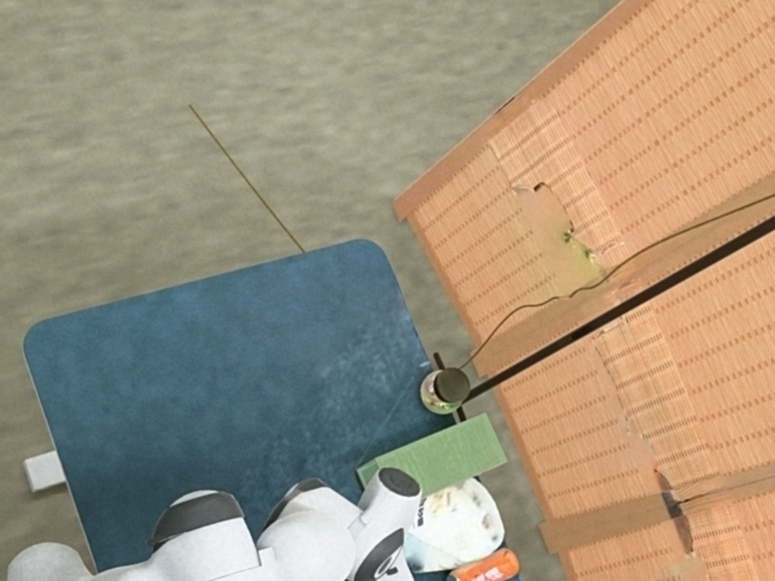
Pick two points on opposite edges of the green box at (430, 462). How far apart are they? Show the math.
True size ≈ 9.8 cm
Edge pixels: (421, 439), (442, 490)
Apparent size = √((442 − 421)² + (490 − 439)²) = 55 px
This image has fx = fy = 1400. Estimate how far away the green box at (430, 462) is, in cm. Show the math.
Distance = focal length × true size / apparent size = 1400 × 9.8 / 55 = 249.5 cm
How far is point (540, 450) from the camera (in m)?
3.381
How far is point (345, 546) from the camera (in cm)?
179.9
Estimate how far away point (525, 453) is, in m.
3.433
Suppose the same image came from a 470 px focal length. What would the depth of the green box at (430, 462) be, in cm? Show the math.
Distance = focal length × true size / apparent size = 470 × 9.8 / 55 = 83.7 cm
